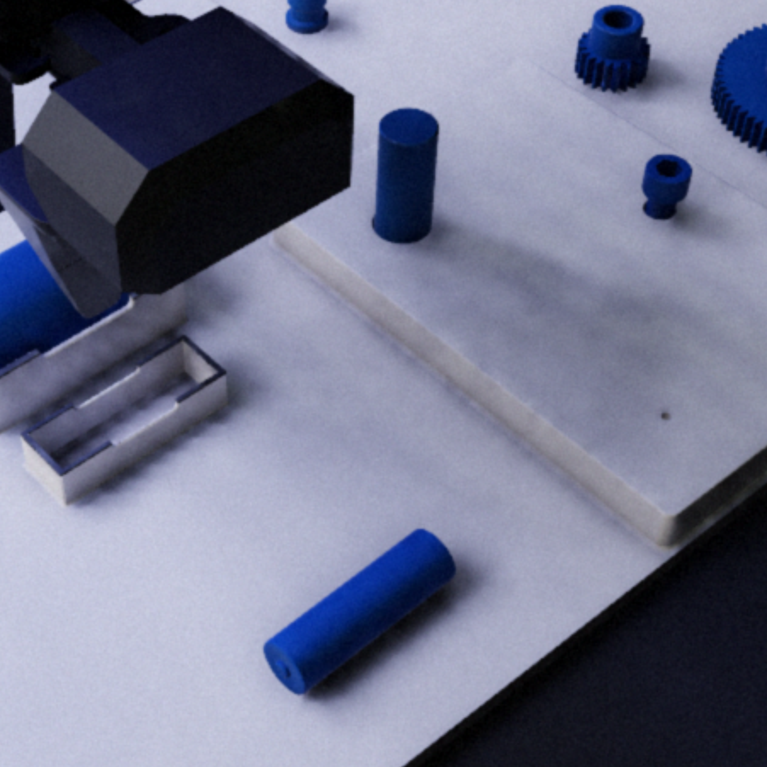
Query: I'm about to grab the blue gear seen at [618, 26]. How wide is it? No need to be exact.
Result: Best guess: 2 centimetres.
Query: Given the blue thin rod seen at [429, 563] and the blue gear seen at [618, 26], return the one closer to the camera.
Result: It looks like the blue thin rod is nearer.
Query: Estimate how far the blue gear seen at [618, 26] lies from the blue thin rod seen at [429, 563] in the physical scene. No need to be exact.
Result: Roughly 22 centimetres.
